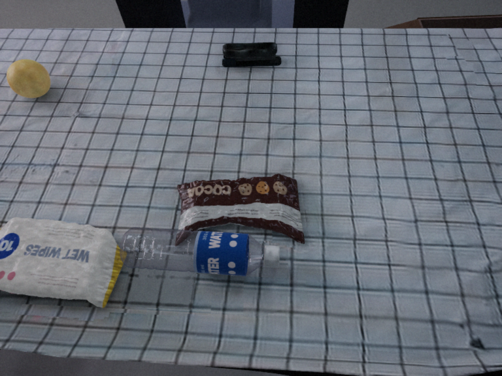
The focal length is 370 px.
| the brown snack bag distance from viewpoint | 58.2 centimeters |
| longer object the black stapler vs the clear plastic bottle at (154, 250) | the clear plastic bottle |
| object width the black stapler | 4.6 centimeters |
